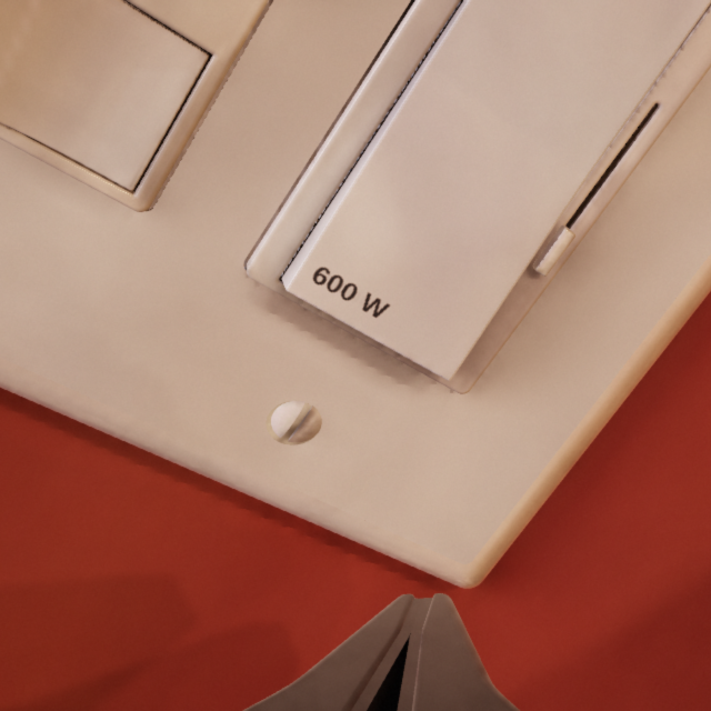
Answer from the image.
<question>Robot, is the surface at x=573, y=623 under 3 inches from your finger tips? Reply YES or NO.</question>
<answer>YES</answer>
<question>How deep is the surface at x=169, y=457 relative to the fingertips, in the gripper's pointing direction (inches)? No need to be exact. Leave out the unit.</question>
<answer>1</answer>
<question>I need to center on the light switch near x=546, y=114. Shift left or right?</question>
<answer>right</answer>
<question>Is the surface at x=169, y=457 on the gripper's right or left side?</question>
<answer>left</answer>
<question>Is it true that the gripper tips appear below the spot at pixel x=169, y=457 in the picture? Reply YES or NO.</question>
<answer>YES</answer>
